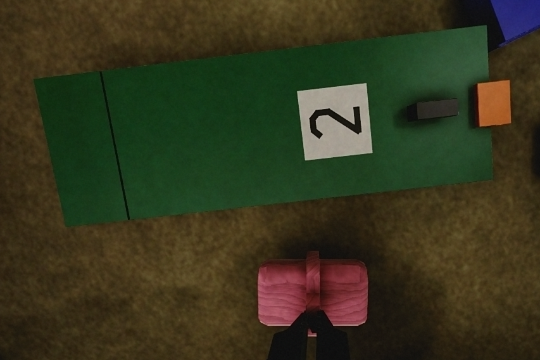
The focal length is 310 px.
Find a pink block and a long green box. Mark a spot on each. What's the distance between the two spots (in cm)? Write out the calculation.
Pink block: pixel (283, 291), depth ≈ 19.2 cm
Long green box: pixel (275, 116), depth ≈ 18.3 cm
Offset across the image ≈ 10.5 cm
Depth offset = 19.2 - 18.3 = 0.9 cm
Distance = √(offset across the image² + depth offset²) = √(10.5² + 0.9²) = 10.5 cm
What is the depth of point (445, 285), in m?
0.255
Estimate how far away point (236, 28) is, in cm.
23.0
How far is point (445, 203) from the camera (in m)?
0.247
